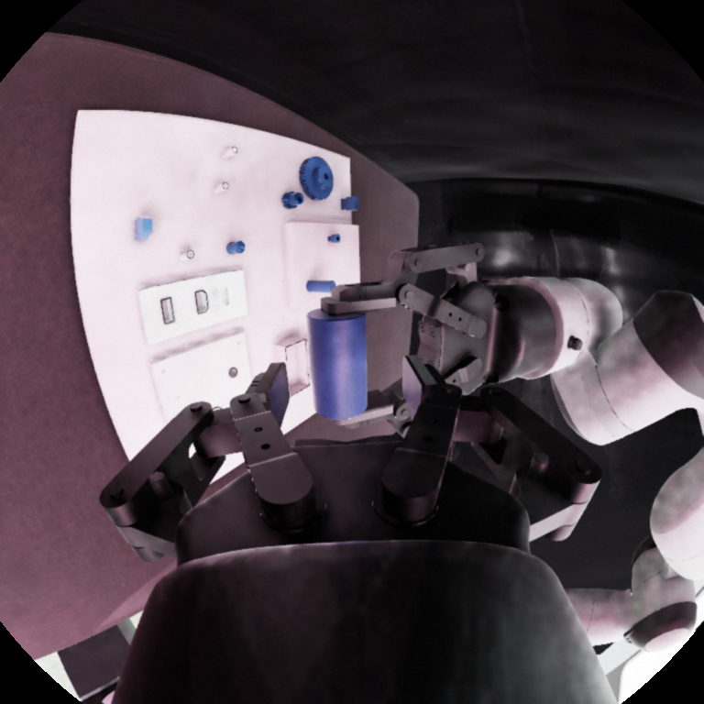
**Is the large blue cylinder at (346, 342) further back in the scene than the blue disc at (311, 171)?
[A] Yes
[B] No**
B

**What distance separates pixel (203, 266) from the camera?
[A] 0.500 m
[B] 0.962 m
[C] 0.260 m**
C

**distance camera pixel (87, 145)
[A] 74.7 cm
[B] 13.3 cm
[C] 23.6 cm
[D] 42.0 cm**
B

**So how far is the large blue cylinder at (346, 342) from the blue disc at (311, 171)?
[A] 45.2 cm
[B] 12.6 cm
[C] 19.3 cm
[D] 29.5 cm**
D

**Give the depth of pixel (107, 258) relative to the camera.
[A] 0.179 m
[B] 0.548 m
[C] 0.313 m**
A

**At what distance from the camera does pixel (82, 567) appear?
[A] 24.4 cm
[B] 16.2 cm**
B

